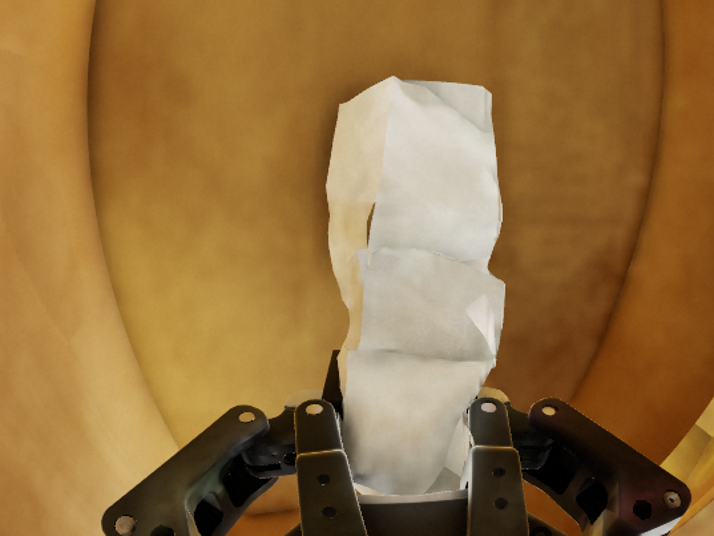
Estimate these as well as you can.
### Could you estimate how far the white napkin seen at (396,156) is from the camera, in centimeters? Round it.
roughly 8 centimeters

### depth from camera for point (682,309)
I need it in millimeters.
roughly 197 millimeters

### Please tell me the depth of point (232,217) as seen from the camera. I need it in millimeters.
roughly 135 millimeters

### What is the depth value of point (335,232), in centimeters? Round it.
roughly 12 centimeters

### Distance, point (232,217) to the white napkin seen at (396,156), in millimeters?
roughly 83 millimeters

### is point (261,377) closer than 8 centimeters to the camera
nope

